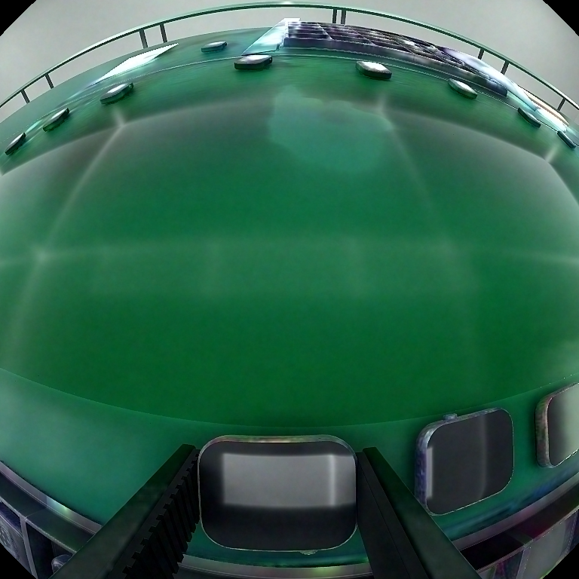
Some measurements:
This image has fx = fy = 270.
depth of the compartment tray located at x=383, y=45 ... 13.0 inches
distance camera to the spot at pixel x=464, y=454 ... 2.8 inches
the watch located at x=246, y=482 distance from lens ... 2.4 inches
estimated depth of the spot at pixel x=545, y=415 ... 2.9 inches
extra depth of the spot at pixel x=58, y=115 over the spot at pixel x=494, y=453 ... 6.4 inches
